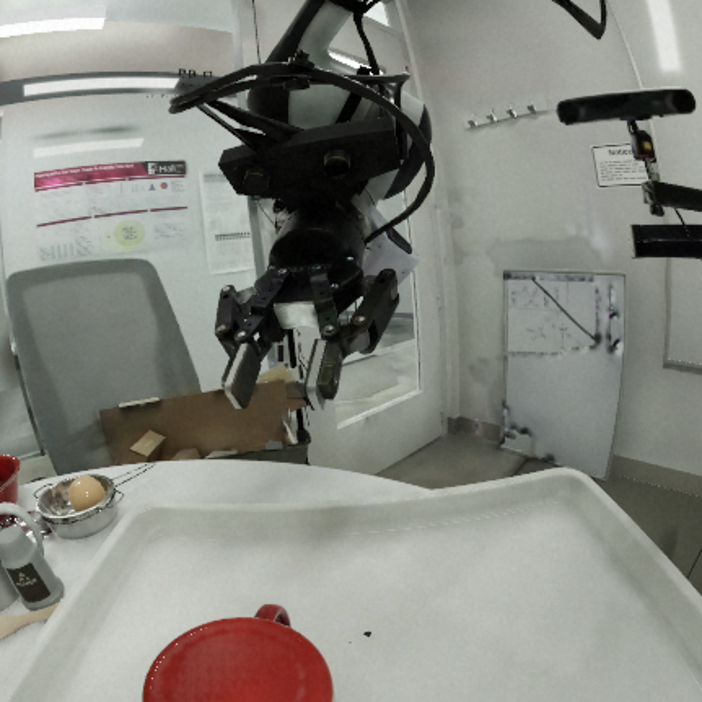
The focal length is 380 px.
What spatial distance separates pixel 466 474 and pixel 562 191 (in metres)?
1.356

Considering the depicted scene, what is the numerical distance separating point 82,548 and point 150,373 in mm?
663

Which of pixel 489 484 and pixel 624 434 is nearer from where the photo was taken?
pixel 489 484

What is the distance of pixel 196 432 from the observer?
787 mm

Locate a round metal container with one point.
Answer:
(98, 520)

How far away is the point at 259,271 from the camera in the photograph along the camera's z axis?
124.2 cm

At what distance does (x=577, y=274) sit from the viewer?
4.613 feet

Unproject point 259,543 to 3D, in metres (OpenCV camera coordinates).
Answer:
(-0.078, 0.171, 0.297)

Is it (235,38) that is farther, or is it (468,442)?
(468,442)

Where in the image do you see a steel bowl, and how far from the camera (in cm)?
[49,508], 29.8 cm

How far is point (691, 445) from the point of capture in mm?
1122

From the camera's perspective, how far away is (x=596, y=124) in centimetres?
116.6

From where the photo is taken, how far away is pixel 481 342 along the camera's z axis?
1.897m

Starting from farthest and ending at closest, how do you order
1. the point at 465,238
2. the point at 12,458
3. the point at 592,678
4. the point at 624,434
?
the point at 465,238
the point at 624,434
the point at 12,458
the point at 592,678

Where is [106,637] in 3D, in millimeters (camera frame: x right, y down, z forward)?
(-170, 207, 172)

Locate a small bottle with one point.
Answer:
(26, 569)

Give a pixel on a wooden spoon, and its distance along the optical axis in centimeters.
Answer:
(4, 624), 14.8 centimeters

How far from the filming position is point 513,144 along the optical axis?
1483 mm

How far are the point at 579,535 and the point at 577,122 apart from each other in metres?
0.419

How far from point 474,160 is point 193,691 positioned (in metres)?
2.024

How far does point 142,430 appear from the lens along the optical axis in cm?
74.4
